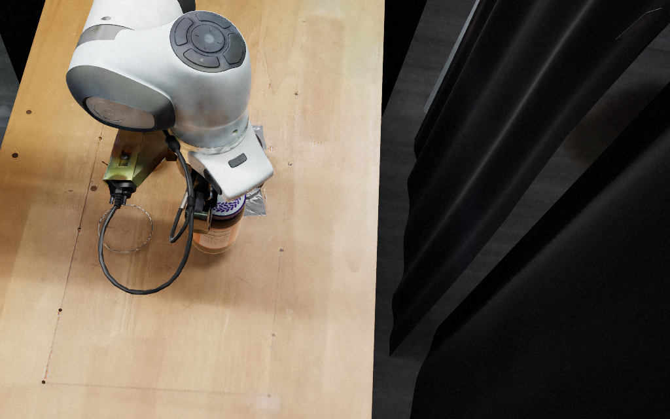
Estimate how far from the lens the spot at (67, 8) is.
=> 1275 millimeters
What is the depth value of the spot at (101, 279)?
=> 1076 millimeters
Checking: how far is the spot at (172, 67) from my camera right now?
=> 683 millimeters
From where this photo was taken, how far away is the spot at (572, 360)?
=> 1001 millimeters
